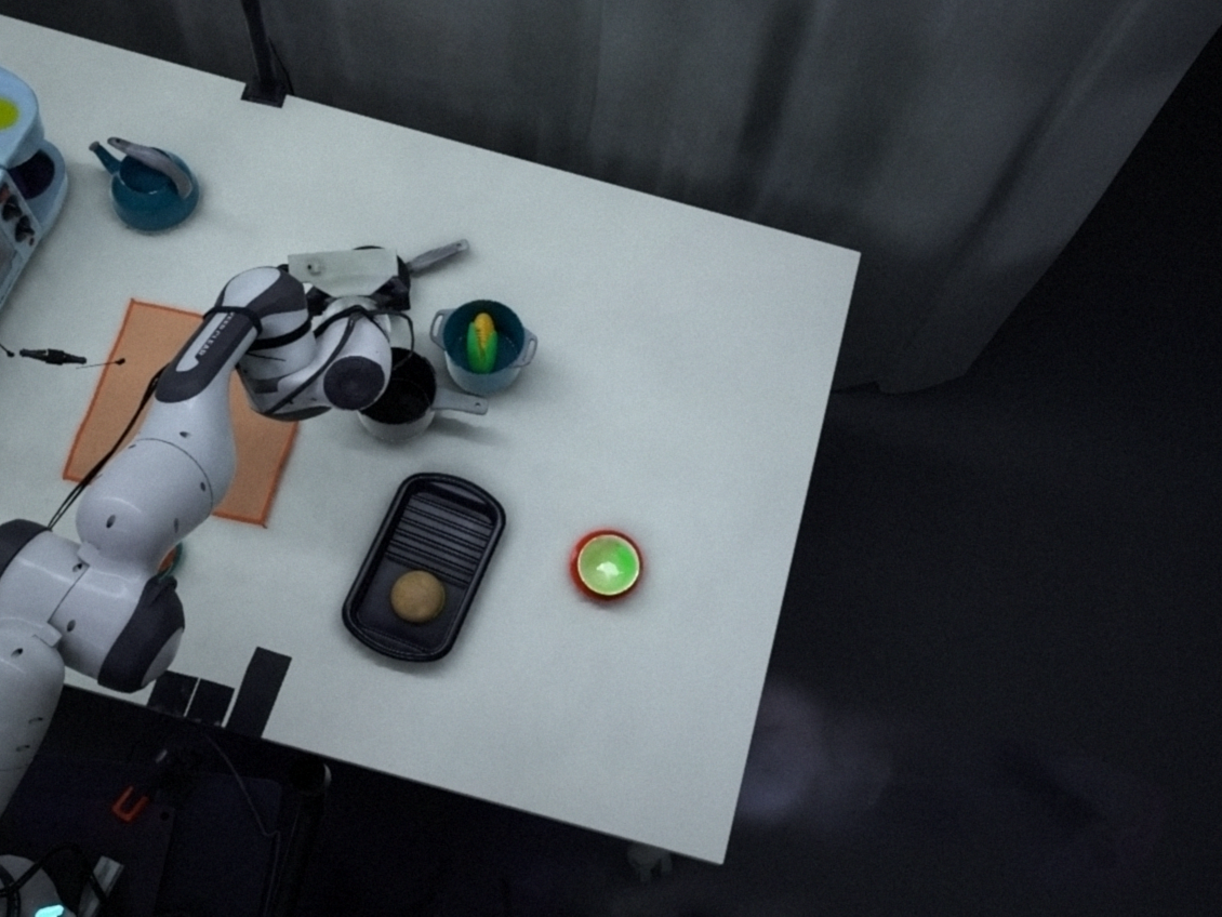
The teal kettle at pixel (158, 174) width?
Around 0.11 meters.
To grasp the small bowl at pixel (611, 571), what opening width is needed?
Around 0.08 meters.
